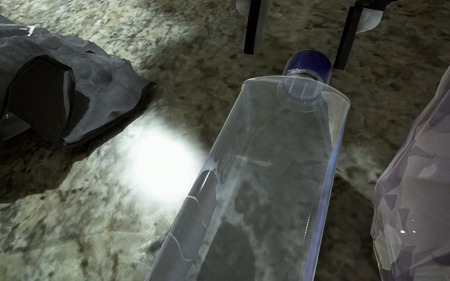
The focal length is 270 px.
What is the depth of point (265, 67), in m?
0.246
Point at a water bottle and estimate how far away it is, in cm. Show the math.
Location: (284, 176)
Endpoints: (203, 163), (324, 223)
Size in the image = √((324 − 203)² + (223 − 163)²) = 135 px
Real size ≈ 5.5 cm
Distance from the camera = focal length × real size / size in the image = 270 × 5.5 / 135 = 11.0 cm
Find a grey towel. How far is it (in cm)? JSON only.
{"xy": [96, 88], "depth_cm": 24.0}
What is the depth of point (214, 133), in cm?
20.8
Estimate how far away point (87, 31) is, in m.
0.326
